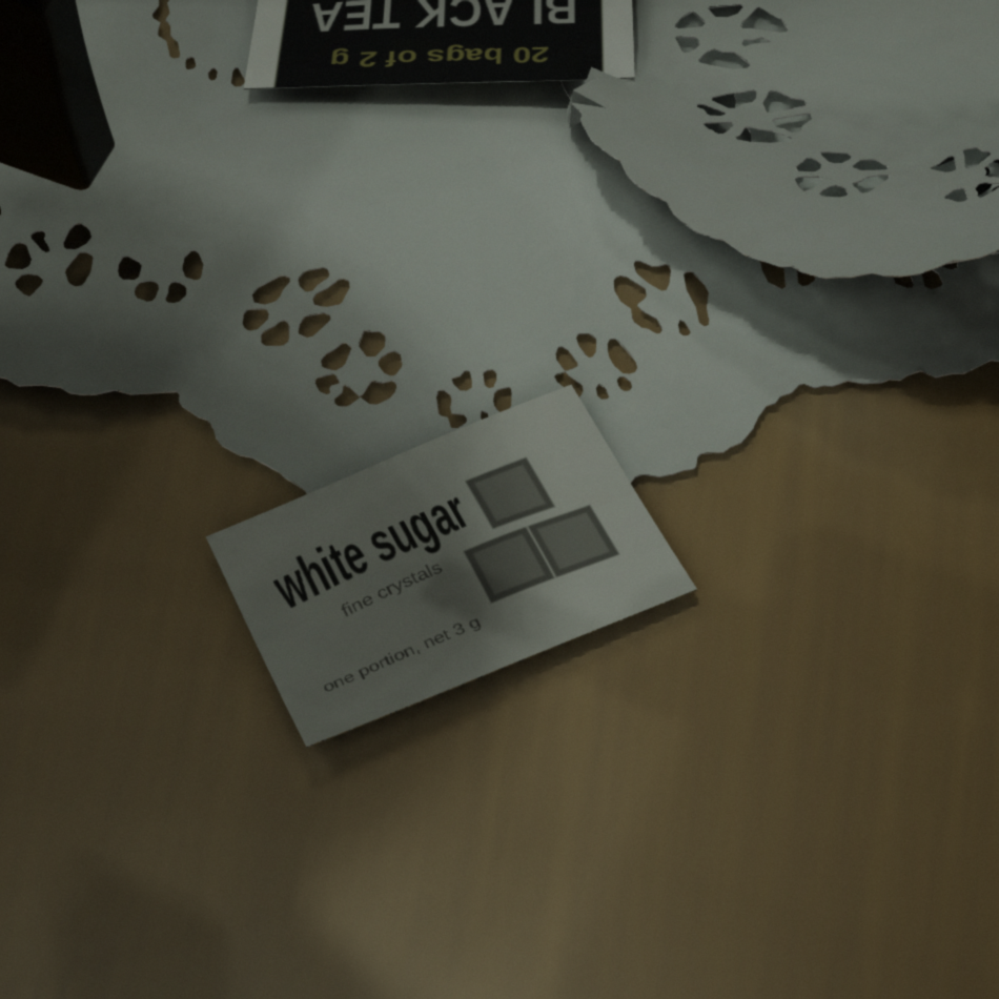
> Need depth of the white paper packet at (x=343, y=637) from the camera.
501mm
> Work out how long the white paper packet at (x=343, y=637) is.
55mm
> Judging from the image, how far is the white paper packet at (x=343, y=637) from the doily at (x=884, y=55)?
120mm
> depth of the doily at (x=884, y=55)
540mm
